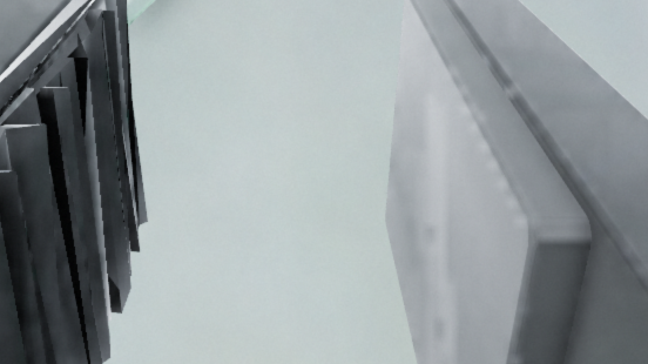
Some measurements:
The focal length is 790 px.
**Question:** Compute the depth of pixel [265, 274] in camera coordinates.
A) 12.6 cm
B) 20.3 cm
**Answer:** B

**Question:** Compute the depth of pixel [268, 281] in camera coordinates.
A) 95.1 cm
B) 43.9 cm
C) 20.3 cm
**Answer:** C

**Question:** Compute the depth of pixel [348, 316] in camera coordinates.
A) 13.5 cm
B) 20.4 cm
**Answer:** B

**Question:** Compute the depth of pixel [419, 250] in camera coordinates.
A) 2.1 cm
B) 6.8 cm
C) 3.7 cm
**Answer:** B

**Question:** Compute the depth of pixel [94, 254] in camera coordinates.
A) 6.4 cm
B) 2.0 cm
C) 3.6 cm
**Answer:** A

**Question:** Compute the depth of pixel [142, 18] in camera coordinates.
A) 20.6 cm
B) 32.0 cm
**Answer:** A

